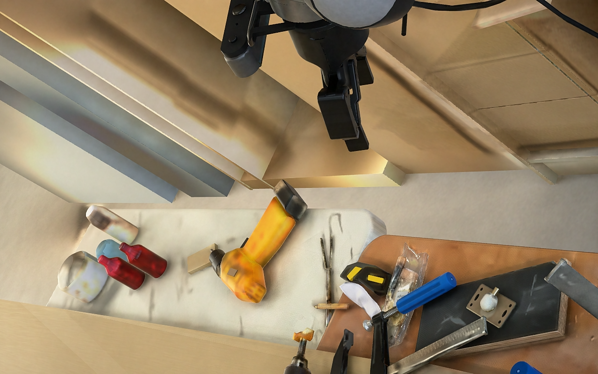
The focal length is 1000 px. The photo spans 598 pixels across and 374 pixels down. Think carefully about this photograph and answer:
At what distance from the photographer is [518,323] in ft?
4.28

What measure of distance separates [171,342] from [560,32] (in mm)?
1029

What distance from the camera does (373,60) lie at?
251.1cm

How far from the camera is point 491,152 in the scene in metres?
2.73

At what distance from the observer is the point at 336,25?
928 mm

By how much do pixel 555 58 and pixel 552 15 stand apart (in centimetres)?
8.9

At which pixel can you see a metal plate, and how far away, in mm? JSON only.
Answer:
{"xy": [492, 298], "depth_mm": 1345}

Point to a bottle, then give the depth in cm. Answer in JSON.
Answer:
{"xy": [117, 228], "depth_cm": 240.8}

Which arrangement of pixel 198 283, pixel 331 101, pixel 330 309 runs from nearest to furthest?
pixel 331 101 < pixel 330 309 < pixel 198 283

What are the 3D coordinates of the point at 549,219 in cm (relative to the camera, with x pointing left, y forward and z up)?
(-64.2, 257.0, -8.2)

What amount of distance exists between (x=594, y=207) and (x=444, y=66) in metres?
0.53

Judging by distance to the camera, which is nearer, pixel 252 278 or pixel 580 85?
pixel 252 278

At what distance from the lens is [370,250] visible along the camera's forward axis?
1665 millimetres

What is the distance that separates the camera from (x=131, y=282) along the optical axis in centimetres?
226.2

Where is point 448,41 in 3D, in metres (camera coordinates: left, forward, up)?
(-0.330, 2.220, 0.322)

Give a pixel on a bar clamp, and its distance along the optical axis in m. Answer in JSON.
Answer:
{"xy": [397, 367], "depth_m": 1.412}

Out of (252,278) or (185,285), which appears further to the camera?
(185,285)

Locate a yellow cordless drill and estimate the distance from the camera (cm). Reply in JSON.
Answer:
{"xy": [250, 258], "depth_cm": 189.5}

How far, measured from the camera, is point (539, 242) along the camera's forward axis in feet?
8.38

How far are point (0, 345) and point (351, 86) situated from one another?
194.0 centimetres

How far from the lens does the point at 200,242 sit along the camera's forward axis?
2171 millimetres
